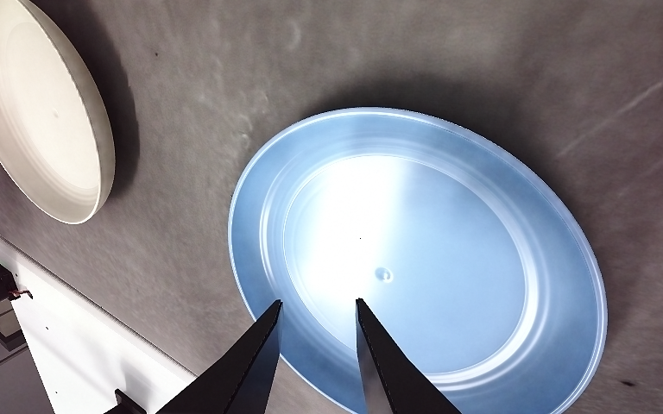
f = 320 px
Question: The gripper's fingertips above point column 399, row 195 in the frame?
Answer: No.

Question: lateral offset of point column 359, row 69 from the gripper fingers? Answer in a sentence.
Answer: I need to move sideways to line up with point column 359, row 69, and the move is 0.019 m to the right.

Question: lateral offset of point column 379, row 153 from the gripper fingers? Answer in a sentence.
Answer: I need to move sideways to line up with point column 379, row 153, and the move is 0.029 m to the right.

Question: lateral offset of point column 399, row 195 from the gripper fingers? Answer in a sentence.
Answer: I need to move sideways to line up with point column 399, row 195, and the move is 0.040 m to the right.

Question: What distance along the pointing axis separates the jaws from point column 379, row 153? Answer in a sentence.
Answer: Point column 379, row 153 lies ahead of the gripper tips, along the gripper axis, by 0.056 m.

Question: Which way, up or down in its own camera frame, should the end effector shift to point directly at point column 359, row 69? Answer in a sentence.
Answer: Judging by the wrist camera, the tool tip reaches alignment with point column 359, row 69 by moving up.

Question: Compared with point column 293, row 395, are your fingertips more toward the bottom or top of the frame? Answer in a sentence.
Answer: The fingertips are closer to the top edge than point column 293, row 395.

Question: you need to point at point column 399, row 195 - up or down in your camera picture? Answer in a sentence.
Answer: Judging by the wrist camera, the tool tip reaches alignment with point column 399, row 195 by moving up.

